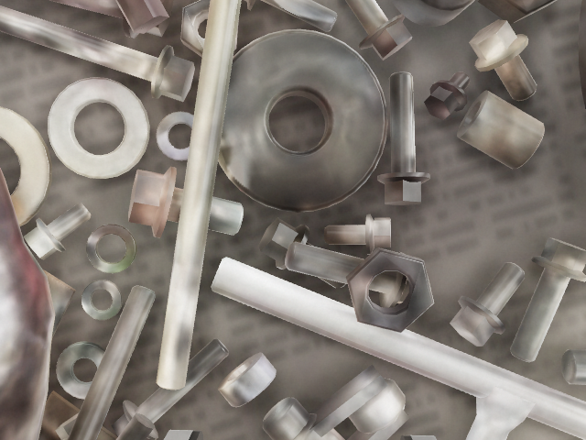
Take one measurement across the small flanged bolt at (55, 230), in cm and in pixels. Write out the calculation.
Real size ≈ 1.5 cm
Edge pixels: (34, 252), (82, 204)
Size in the image = √((82 − 34)² + (252 − 204)²) = 68 px
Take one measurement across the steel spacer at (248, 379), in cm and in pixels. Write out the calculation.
Real size ≈ 1.3 cm
Edge pixels: (226, 398), (269, 362)
Size in the image = √((269 − 226)² + (398 − 362)²) = 56 px
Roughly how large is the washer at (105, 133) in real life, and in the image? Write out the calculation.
Real size ≈ 2.3 cm
Edge pixels: (55, 99), (141, 157)
Size in the image = √((141 − 55)² + (157 − 99)²) = 104 px
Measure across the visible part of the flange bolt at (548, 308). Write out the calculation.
Real size ≈ 2.6 cm
Edge pixels: (539, 349), (564, 242)
Size in the image = √((564 − 539)² + (349 − 242)²) = 110 px
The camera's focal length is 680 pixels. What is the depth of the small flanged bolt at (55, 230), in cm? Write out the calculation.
Distance from the camera = focal length × real size / size in the image = 680 × 1.5 / 68 = 15.0 cm
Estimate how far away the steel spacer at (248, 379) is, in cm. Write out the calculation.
Distance from the camera = focal length × real size / size in the image = 680 × 1.3 / 56 = 15.8 cm
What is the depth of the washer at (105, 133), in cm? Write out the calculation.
Distance from the camera = focal length × real size / size in the image = 680 × 2.3 / 104 = 15.0 cm
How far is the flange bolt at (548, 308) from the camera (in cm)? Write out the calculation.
Distance from the camera = focal length × real size / size in the image = 680 × 2.6 / 110 = 16.1 cm
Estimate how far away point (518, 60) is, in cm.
15.2
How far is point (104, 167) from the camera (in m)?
0.154
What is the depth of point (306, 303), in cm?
15.2
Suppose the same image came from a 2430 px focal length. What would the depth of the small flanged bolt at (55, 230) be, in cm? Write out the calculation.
Distance from the camera = focal length × real size / size in the image = 2430 × 1.5 / 68 = 53.6 cm
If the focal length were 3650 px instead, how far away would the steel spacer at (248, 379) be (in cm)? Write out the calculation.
Distance from the camera = focal length × real size / size in the image = 3650 × 1.3 / 56 = 84.7 cm
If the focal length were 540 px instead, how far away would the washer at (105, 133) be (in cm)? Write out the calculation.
Distance from the camera = focal length × real size / size in the image = 540 × 2.3 / 104 = 11.9 cm
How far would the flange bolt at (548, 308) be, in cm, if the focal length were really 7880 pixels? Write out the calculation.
Distance from the camera = focal length × real size / size in the image = 7880 × 2.6 / 110 = 186.3 cm
